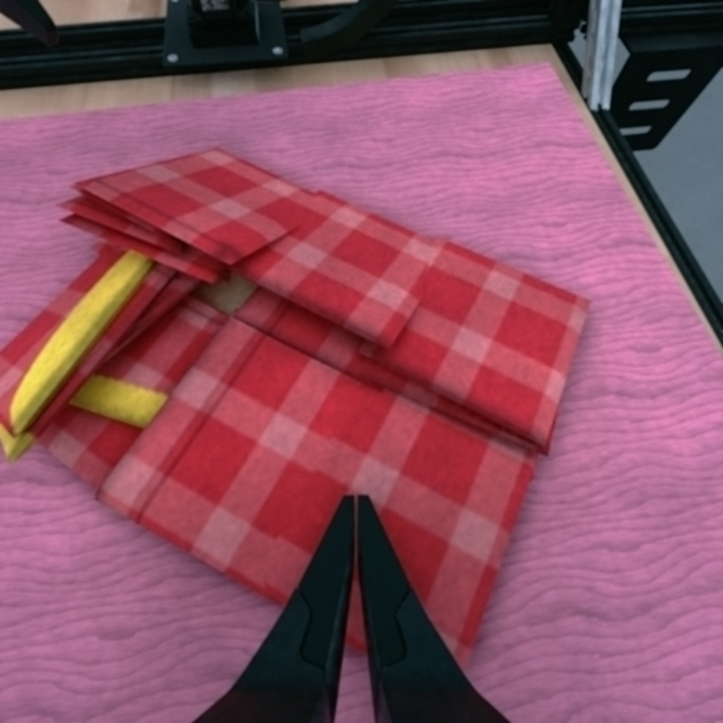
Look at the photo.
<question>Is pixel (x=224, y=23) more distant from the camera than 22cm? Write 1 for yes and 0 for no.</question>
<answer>1</answer>
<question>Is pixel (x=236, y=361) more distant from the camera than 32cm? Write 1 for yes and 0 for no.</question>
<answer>0</answer>
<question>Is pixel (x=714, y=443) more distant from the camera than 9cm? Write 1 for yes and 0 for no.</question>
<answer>1</answer>
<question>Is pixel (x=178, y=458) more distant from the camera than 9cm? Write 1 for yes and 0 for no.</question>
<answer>1</answer>
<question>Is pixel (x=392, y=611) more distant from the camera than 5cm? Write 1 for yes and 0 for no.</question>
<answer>1</answer>
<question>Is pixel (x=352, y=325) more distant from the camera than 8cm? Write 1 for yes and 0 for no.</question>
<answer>1</answer>
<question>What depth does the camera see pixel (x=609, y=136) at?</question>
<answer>40.2cm</answer>
